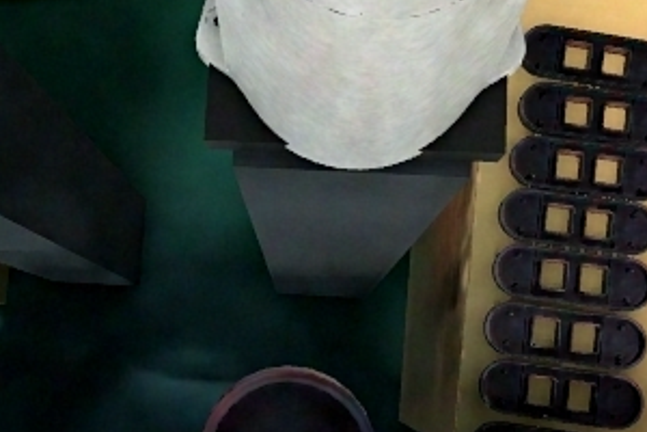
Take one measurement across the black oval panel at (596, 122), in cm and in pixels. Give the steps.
Physical span ≈ 5.2 cm
Endpoints: (594, 142), (600, 88)
Span in pixels = √((600 - 594)² + (142 - 88)²) = 54 px
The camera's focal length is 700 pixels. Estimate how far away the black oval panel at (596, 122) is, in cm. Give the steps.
Depth = focal length × physical span / span in pixels = 700 × 5.2 / 54 = 67.4 cm
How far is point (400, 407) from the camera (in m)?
1.077
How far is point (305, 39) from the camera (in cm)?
29.5
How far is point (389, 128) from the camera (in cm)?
36.1
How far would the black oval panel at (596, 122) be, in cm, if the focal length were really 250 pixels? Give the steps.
Depth = focal length × physical span / span in pixels = 250 × 5.2 / 54 = 24.1 cm
